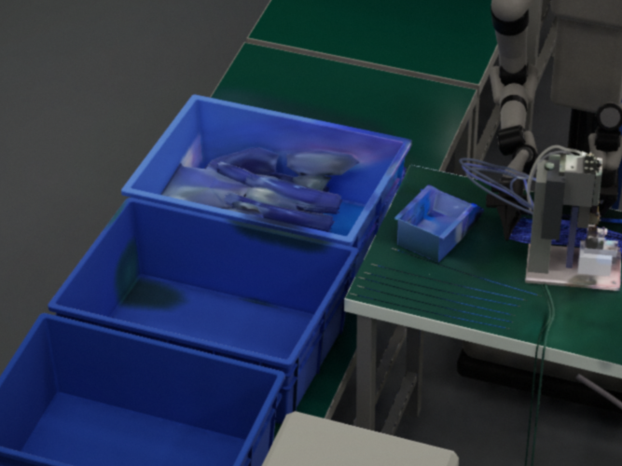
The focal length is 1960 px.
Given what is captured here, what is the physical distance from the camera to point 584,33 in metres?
4.637

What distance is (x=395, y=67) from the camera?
18.058ft

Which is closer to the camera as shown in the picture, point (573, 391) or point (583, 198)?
point (583, 198)

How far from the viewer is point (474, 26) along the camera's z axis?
5645 mm

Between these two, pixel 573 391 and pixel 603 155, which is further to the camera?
pixel 573 391

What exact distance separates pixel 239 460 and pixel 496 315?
2.247 ft

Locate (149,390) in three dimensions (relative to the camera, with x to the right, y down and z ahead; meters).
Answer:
(-0.368, 0.359, 4.470)

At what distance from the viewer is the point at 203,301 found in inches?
189.15

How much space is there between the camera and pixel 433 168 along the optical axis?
5.178m

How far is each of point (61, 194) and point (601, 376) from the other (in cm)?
179.8

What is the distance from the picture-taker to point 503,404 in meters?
5.288

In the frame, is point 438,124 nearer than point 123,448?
No

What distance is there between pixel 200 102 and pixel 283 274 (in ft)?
1.902

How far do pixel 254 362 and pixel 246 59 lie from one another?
1.402 metres

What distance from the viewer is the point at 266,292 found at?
477.0 cm

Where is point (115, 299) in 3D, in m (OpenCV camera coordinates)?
(-0.477, 0.163, 4.772)

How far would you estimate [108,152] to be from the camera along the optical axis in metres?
6.094

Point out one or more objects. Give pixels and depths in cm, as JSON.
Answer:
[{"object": "grey press machine", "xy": [554, 178], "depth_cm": 425.5}, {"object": "blue plastic bin", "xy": [435, 228], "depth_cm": 457.8}]
